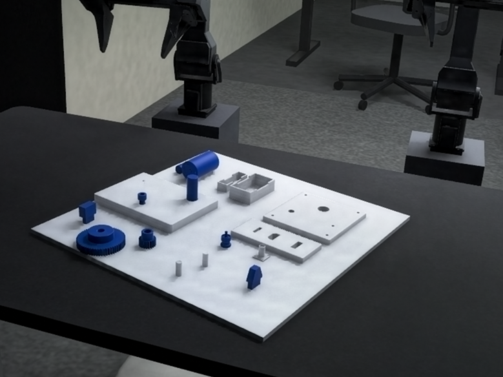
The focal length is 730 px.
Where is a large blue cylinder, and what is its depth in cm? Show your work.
Location: (204, 160)
Opposite edges: (183, 174), (218, 156)
Size in the image = √((218 − 183)² + (174 − 156)²) = 39 px
Physical size ≈ 6.6 cm
Depth = focal length × physical size ÷ size in the image = 730 × 6.6 ÷ 39 = 123.5 cm
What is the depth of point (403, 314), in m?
0.865
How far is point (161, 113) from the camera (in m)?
1.479
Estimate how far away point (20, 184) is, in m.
1.132
